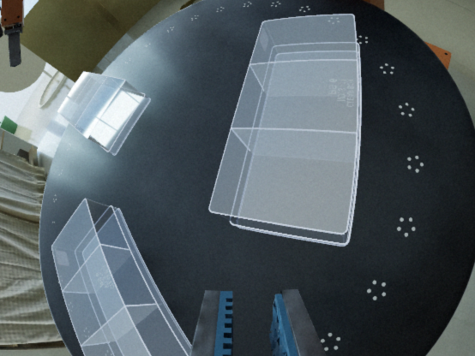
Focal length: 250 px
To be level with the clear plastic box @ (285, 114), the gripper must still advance 0.117 meters.
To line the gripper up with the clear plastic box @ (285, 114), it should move 0.031 meters right and 0.078 meters up.
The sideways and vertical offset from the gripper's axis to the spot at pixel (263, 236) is 0.018 meters right and 0.023 meters down.
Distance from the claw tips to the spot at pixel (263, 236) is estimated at 0.134 meters.
